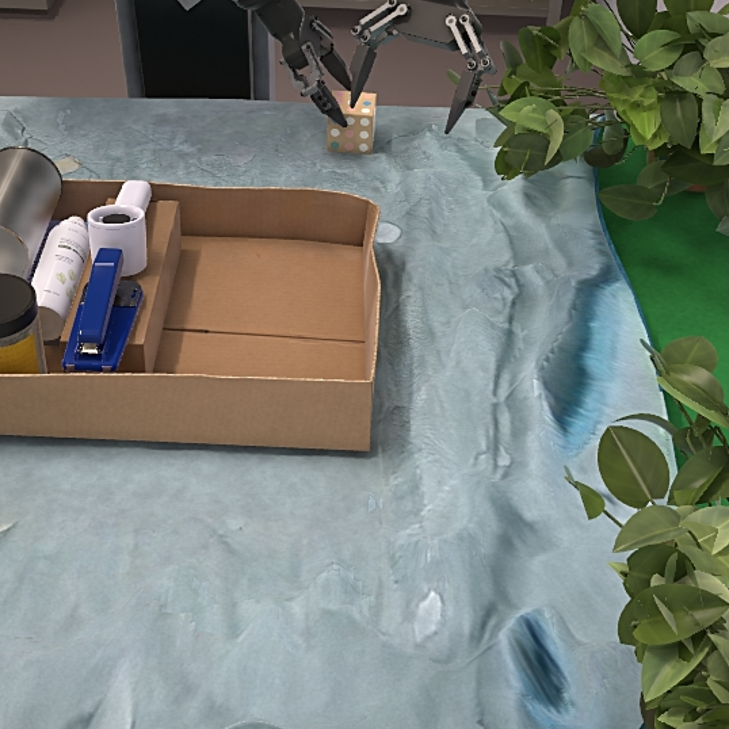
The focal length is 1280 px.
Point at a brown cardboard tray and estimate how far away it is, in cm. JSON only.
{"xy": [283, 320], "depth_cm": 132.8}
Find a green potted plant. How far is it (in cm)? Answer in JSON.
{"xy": [684, 109], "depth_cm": 133.1}
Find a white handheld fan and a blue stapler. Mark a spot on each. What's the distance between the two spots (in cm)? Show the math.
White handheld fan: at (114, 233), depth ≈ 123.5 cm
Blue stapler: at (107, 340), depth ≈ 115.2 cm
Gap across the image ≈ 10.4 cm
Depth gap = 123.5 − 115.2 = 8.3 cm
Distance = √(gap across the image² + depth gap²) = √(10.4² + 8.3²) = 13.3 cm
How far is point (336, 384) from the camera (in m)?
1.138
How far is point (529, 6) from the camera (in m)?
3.429
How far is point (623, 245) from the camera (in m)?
1.488
